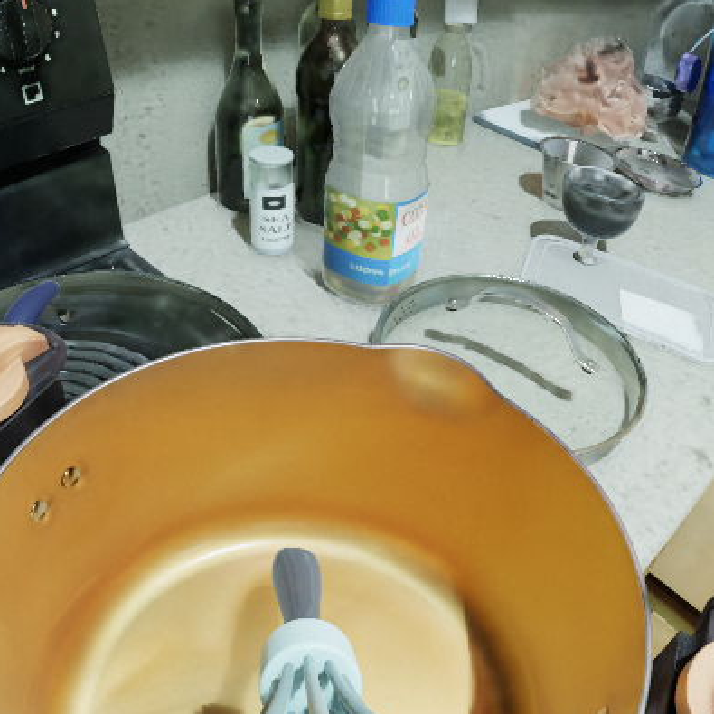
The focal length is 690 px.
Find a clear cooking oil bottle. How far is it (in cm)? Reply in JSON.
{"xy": [378, 71], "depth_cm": 47.8}
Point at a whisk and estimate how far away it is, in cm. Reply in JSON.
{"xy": [297, 682], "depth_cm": 15.5}
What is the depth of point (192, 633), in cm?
32.3
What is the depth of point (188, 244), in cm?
70.0
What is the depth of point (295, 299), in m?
0.627
